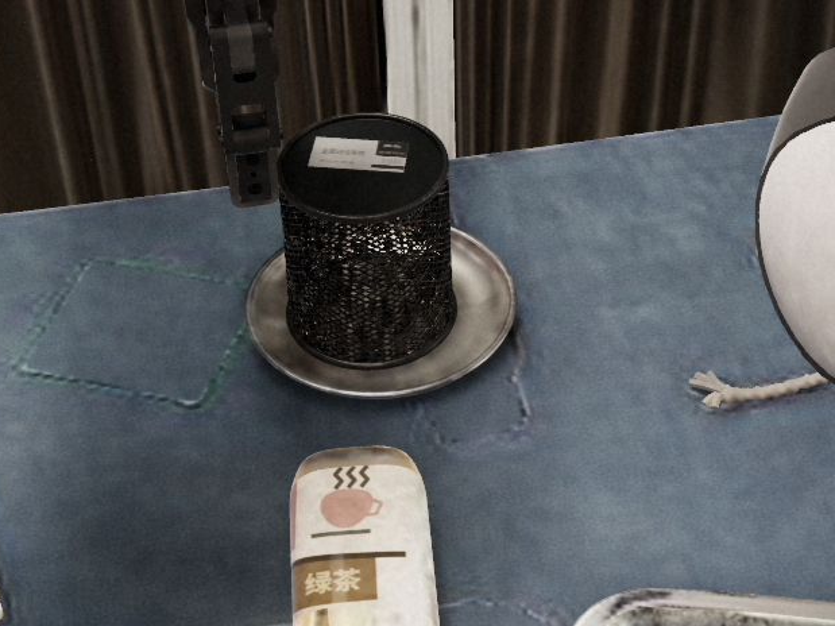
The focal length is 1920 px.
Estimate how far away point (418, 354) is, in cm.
95.8
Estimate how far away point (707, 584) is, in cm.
85.0
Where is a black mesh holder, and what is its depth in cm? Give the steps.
Pixel: (367, 146)
Edges: (359, 112), (374, 371)
Span in the image = √((374 − 359)² + (371 − 112)²) = 259 px
Actual span ≈ 12.8 cm
Depth = focal length × actual span / span in the image = 1920 × 12.8 / 259 = 94.9 cm
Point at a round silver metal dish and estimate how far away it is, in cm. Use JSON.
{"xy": [486, 315], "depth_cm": 98.1}
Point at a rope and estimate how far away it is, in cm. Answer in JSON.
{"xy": [699, 381], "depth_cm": 93.2}
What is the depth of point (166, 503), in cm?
90.6
